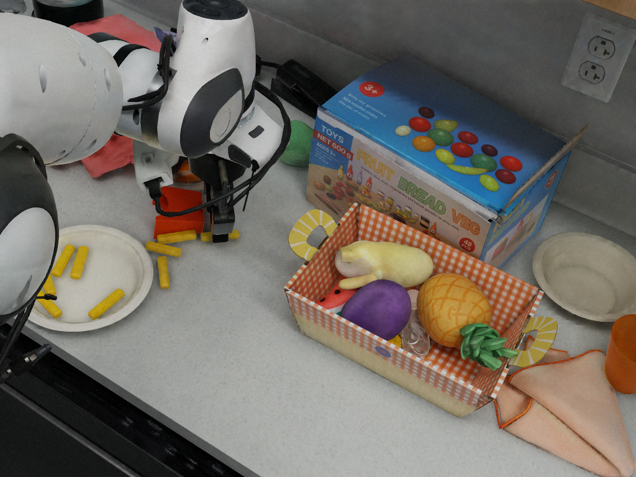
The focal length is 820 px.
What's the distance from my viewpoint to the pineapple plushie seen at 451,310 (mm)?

970

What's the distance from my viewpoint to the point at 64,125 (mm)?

580

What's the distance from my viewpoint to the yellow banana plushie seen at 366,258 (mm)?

1001

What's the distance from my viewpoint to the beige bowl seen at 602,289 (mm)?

1137

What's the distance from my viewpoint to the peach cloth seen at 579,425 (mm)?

966

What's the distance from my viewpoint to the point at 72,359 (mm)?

1005

